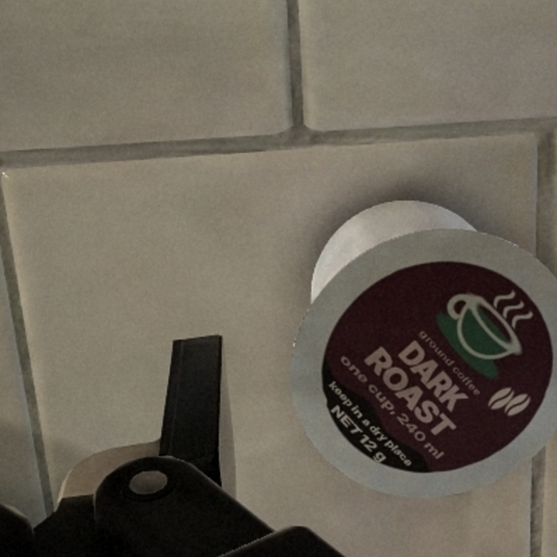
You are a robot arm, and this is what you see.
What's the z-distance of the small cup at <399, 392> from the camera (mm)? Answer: 183
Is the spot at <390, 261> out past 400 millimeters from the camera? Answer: No.
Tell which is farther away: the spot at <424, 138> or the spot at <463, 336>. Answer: spot at <424, 138>
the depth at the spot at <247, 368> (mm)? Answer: 231
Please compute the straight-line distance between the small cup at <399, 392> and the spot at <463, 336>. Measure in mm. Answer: 15
